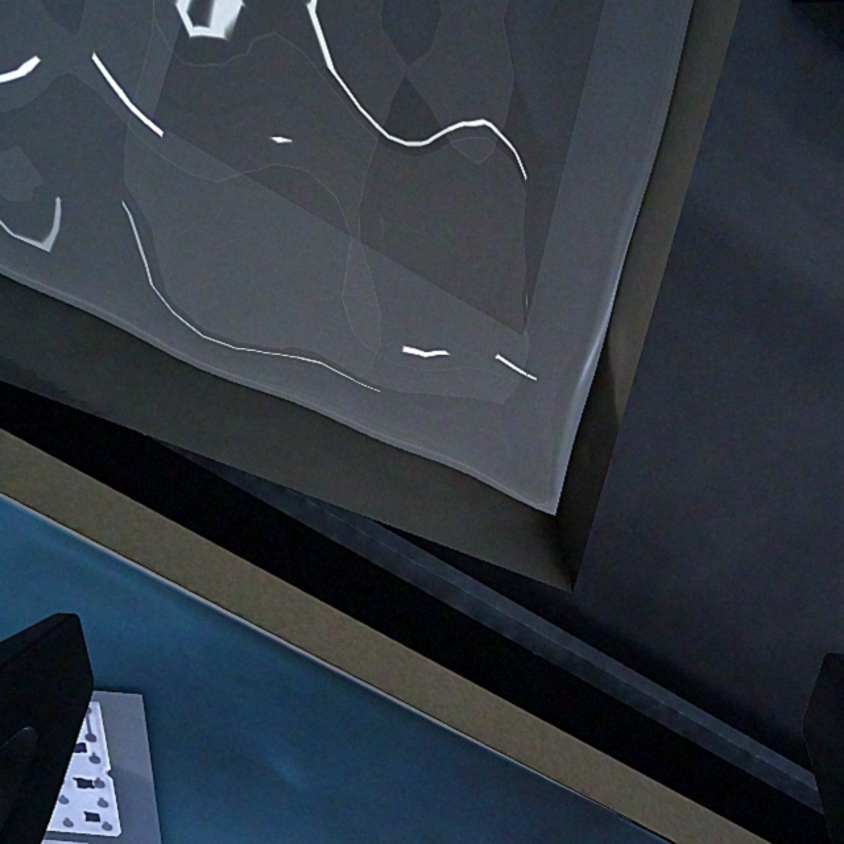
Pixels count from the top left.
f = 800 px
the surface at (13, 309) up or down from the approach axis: down
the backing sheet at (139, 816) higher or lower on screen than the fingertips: lower
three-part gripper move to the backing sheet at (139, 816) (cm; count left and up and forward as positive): (12.6, -21.6, 12.7)
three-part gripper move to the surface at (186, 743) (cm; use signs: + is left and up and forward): (10.2, -17.6, 13.2)
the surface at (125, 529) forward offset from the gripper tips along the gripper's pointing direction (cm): 14.8
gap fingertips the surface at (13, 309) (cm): 44.7
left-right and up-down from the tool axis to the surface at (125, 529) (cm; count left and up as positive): (11.7, -8.6)
